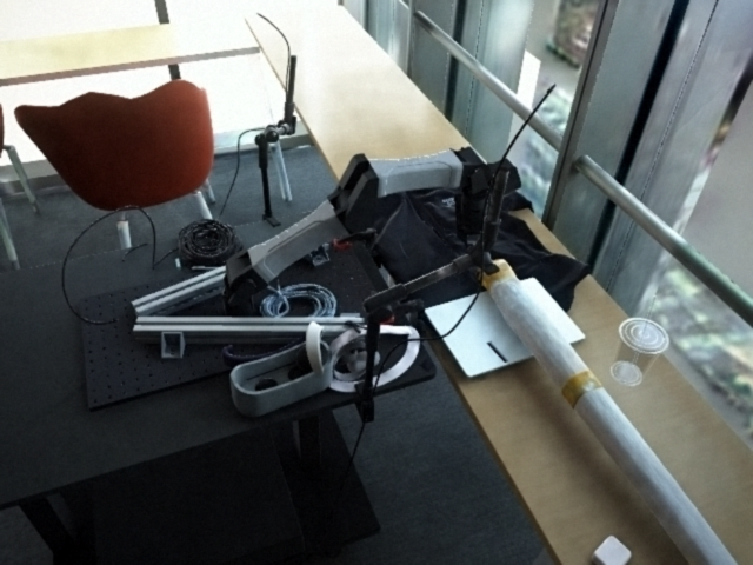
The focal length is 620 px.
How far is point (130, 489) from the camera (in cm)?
161.5
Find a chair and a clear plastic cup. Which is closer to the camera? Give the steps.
Chair: pixel (161, 135), depth ≈ 218.6 cm
Clear plastic cup: pixel (633, 367), depth ≈ 122.5 cm
Compare the depths: 122.5 < 218.6
Closer: clear plastic cup
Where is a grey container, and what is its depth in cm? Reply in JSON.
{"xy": [291, 365], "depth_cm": 118.8}
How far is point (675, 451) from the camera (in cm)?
115.9
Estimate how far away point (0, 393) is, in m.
1.152
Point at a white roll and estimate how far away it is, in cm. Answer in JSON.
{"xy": [513, 301], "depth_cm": 131.5}
